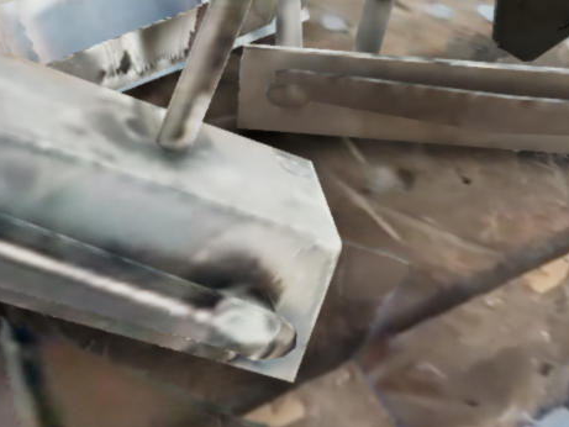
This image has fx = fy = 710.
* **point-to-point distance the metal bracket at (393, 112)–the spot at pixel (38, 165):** 11.1 cm
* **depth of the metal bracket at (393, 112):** 21.0 cm
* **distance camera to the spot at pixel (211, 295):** 14.1 cm
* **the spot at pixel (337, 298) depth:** 19.3 cm
